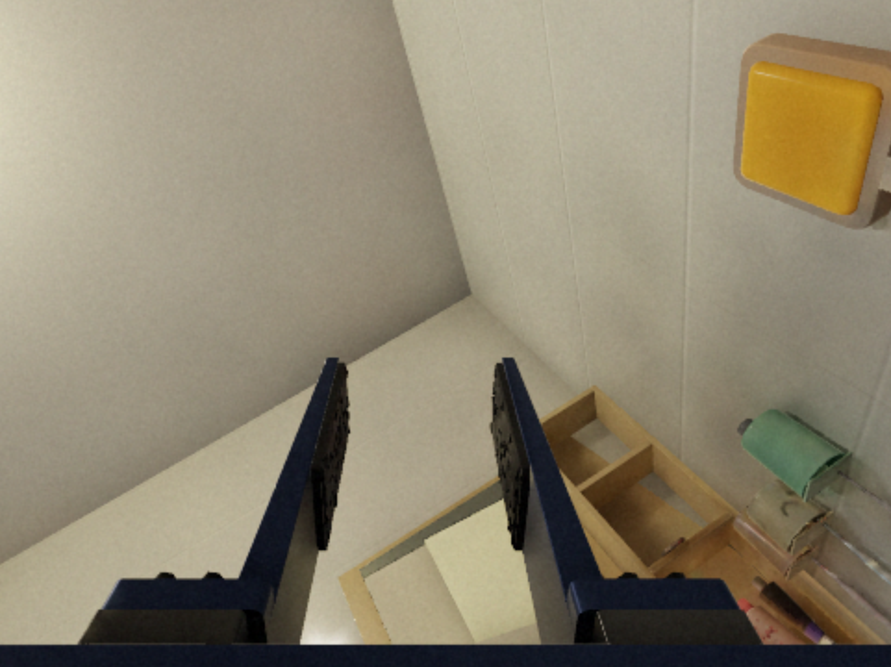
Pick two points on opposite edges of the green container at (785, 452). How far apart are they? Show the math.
Physical size ≈ 7.9 cm
Endpoints: (770, 471), (806, 428)
Size in the image = √((806 - 770)² + (471 - 428)²) = 56 px
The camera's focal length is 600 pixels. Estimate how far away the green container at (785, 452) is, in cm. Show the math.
Depth = focal length · physical size / size in the image = 600 · 7.9 / 56 = 84.6 cm
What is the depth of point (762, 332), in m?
0.859
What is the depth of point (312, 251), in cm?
167.6
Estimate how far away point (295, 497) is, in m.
0.125
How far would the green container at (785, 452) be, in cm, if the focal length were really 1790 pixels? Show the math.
Depth = focal length · physical size / size in the image = 1790 · 7.9 / 56 = 252.5 cm
